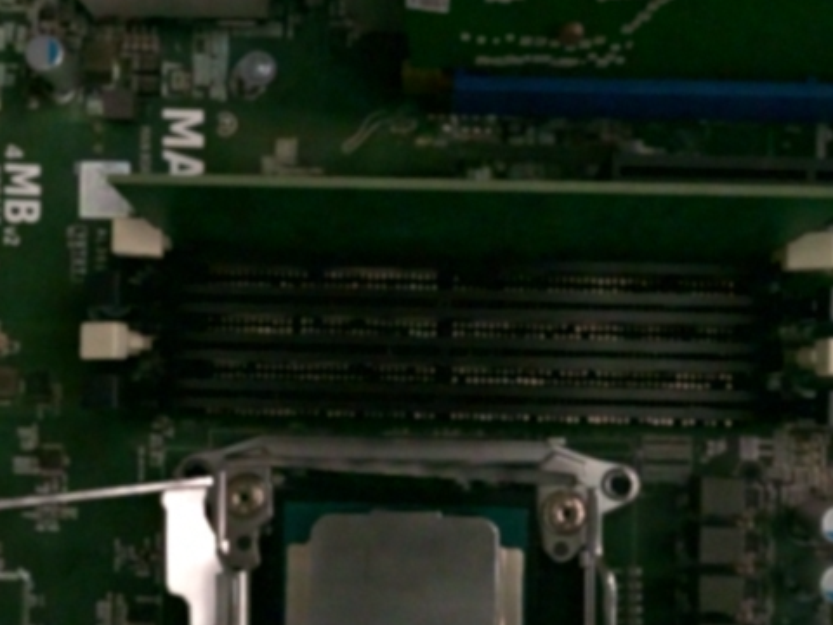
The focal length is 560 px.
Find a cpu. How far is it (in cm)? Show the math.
Position in the image: (438, 573)
Opposite edges: (283, 609), (524, 614)
Apparent size = √((524 − 283)² + (614 − 609)²) = 241 px
True size ≈ 5.2 cm
Depth = focal length × true size ÷ apparent size = 560 × 5.2 ÷ 241 = 12.1 cm
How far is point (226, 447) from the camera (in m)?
0.13
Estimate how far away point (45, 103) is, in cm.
13.1
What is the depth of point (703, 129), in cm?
13.1
